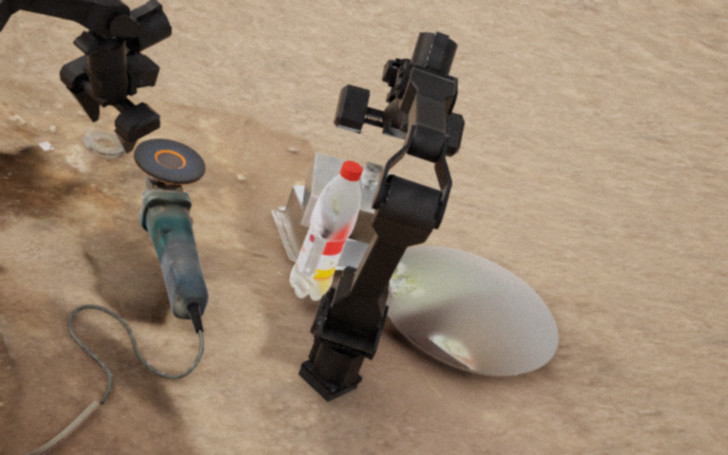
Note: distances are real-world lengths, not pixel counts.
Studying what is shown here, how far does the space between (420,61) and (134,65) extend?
0.49 m

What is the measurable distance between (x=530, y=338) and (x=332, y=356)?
37.8cm

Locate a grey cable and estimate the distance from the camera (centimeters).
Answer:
[96, 405], 172.0 centimeters

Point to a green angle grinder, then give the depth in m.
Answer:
(184,162), 2.060 m

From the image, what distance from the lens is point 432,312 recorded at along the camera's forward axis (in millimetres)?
2053

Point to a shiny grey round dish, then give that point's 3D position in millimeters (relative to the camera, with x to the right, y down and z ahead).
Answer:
(433, 313), at (104, 128, 2052)

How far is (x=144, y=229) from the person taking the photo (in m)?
2.05

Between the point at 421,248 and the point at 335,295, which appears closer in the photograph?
the point at 335,295

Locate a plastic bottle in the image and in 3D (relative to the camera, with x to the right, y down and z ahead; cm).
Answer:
[329, 245], at (-5.0, 2.5, 198.0)

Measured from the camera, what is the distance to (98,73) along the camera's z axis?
2065 millimetres

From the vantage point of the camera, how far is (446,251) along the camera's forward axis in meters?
2.21

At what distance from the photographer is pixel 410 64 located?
1.88m

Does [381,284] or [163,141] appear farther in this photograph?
[163,141]

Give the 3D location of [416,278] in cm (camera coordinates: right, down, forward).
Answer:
(8.0, 7.8, 210.7)

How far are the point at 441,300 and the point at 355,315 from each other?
0.899ft

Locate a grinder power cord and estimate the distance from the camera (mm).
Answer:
(202,338), 1854 mm

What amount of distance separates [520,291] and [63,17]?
811mm

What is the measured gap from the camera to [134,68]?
83.45 inches

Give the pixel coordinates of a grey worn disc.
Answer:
(93, 141)

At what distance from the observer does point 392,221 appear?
1627 mm

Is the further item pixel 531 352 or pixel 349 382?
pixel 531 352

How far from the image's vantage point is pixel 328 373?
186.4 cm

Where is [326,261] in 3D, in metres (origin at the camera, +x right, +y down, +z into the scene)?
(-0.054, 0.049, 1.997)
